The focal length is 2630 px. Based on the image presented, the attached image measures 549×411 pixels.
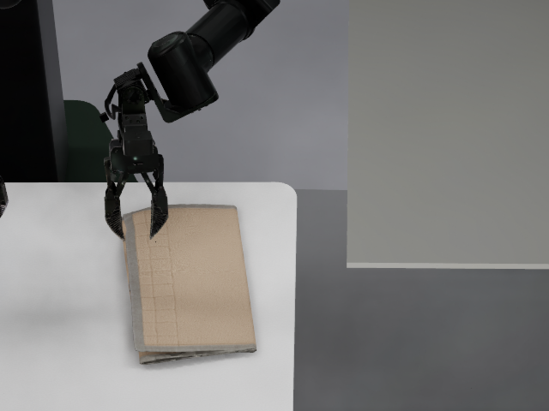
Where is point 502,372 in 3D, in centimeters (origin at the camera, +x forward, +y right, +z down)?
(541.0, 46.8, 34.5)

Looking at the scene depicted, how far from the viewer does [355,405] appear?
5357 millimetres

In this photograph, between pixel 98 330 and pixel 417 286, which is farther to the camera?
pixel 417 286

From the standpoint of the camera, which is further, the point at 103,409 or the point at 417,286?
the point at 417,286

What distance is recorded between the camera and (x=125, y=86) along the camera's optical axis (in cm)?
431.5

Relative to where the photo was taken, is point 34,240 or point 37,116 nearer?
point 34,240

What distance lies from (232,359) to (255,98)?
5.331 feet

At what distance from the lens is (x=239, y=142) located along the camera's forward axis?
586.4 cm

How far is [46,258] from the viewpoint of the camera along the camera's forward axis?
4.580 metres

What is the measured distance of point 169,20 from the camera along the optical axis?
6.135 m

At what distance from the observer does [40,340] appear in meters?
4.450

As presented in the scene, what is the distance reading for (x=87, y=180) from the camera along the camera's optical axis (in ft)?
17.567

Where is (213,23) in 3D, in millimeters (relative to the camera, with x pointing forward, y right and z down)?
(4411, -103, -306)

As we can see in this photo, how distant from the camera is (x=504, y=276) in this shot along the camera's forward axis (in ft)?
18.330

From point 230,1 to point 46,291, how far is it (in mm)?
591

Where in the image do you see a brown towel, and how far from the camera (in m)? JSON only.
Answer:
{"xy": [184, 282], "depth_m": 4.500}

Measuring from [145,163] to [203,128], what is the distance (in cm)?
153.1

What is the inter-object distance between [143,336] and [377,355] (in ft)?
3.682
